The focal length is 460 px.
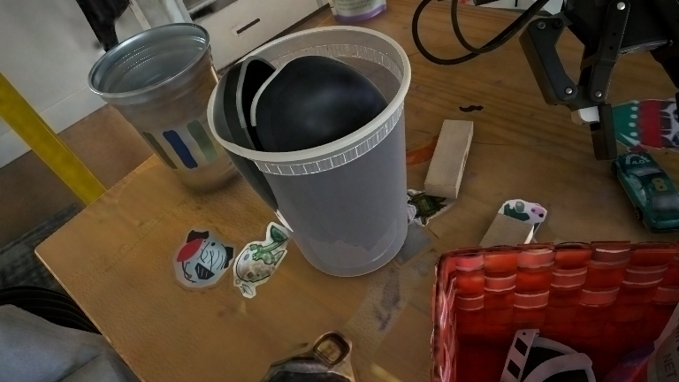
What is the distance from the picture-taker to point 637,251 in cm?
20.7

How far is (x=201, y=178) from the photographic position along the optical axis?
1.340 feet

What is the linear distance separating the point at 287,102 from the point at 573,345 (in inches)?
8.26

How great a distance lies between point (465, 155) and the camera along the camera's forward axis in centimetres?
37.0

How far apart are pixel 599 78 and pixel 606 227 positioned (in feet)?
0.329

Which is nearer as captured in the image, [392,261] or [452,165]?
[392,261]

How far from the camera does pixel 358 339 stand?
11.74 inches

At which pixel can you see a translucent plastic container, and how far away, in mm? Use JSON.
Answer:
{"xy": [338, 237], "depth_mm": 286}

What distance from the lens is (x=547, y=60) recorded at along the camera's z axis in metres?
0.309

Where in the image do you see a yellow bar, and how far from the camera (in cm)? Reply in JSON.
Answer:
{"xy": [43, 136], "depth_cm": 107.5}

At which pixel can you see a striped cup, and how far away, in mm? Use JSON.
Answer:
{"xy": [151, 72], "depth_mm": 405}

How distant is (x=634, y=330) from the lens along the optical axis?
0.809 ft

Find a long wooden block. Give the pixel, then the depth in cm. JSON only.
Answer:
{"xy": [453, 153], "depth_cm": 36.8}

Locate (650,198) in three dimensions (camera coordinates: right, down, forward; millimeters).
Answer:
(201, 5, 298)

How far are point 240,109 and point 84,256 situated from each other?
0.274 meters

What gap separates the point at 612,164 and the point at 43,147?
1.171 meters

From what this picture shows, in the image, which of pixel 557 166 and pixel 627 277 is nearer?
pixel 627 277

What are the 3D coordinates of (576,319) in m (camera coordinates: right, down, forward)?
(0.127, 0.069, 0.246)

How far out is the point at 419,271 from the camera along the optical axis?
0.321 m

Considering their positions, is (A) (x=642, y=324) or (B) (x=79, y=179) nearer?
(A) (x=642, y=324)

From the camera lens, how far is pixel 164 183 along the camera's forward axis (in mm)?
447
